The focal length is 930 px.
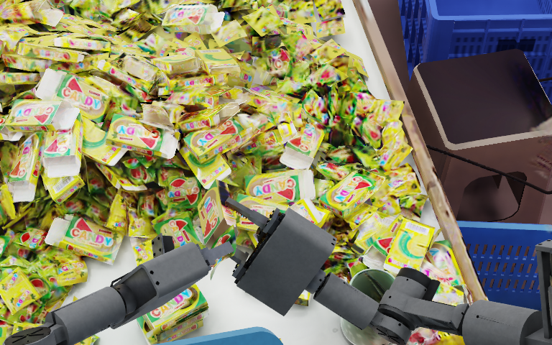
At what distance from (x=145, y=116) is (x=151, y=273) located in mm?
532

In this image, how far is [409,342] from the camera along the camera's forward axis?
1.459 metres

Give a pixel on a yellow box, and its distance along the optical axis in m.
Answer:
(420, 238), 1.535 m

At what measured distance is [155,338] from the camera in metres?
1.464

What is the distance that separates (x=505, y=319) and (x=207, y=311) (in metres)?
0.499

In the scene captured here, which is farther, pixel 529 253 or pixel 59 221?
pixel 529 253

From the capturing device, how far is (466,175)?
206.5cm

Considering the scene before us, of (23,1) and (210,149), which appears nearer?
(210,149)

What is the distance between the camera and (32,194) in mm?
1556

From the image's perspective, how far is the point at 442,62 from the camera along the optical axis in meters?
2.156

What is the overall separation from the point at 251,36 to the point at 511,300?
0.852 m

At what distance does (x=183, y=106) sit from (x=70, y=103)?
195 millimetres

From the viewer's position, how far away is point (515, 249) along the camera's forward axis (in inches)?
77.49

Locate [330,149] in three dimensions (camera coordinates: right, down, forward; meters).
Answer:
(0.099, -0.043, 1.692)

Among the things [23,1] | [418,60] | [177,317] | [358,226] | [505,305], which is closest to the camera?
[505,305]

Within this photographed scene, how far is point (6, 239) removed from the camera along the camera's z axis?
1.568 metres

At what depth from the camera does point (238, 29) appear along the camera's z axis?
1.815 metres

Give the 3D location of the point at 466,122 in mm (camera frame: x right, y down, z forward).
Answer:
(416, -109, 2033)
